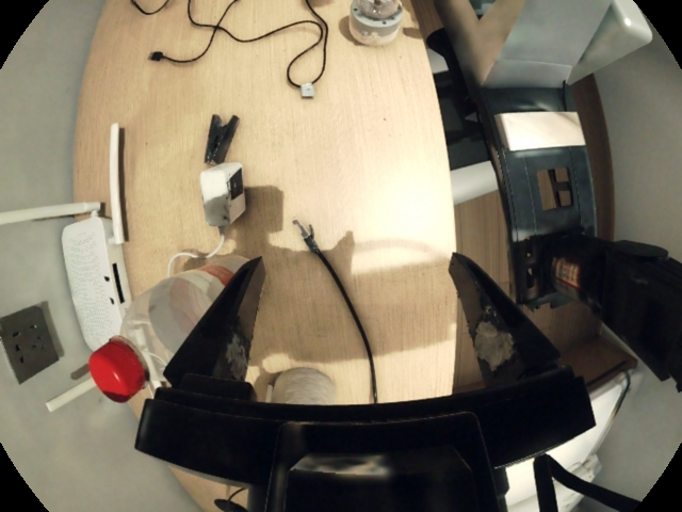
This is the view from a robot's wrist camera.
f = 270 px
(1) What's the camera depth reading for the white adapter at (221, 194)?
Solution: 22.5 cm
(2) From where the camera is, is the black usb cable at (305, 92) the more distant one compared to the spot at pixel (221, 302)? Yes or no?
Solution: yes
(3) What's the depth to the dark wall socket plate at (55, 357)?
Solution: 20.1 cm
